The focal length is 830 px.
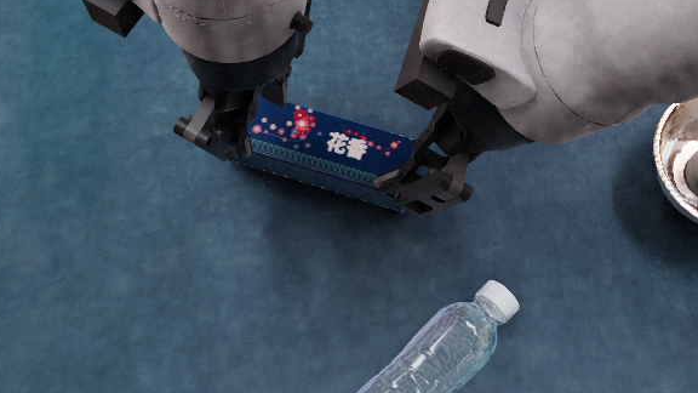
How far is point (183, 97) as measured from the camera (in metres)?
0.739

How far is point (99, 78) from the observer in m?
0.744

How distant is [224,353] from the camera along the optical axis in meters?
0.661

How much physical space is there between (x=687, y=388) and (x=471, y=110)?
320 millimetres

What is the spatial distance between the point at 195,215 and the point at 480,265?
0.800ft

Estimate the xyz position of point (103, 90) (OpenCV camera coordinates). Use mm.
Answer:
(-222, -96, 740)

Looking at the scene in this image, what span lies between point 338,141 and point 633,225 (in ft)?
0.854

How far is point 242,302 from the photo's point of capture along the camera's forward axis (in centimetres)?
67.6

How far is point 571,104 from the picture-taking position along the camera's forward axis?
43.9cm

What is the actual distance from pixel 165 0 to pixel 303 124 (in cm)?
27.2

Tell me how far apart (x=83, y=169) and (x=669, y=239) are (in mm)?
505

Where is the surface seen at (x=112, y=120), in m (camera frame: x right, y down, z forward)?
(-0.211, -0.067, 0.730)

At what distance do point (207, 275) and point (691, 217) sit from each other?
0.403 m

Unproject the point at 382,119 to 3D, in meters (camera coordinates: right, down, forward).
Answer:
(0.030, -0.069, 0.736)

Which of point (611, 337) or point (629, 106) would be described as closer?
point (629, 106)

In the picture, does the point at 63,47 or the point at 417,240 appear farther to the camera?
the point at 63,47

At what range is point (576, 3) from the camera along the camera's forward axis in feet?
1.371

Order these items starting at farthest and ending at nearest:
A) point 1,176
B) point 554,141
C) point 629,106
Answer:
point 1,176, point 554,141, point 629,106

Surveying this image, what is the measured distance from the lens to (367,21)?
77.0cm

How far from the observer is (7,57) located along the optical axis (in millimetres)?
750

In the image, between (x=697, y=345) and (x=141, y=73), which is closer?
(x=697, y=345)

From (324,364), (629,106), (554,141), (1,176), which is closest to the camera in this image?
(629,106)

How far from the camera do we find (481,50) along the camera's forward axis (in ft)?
1.457
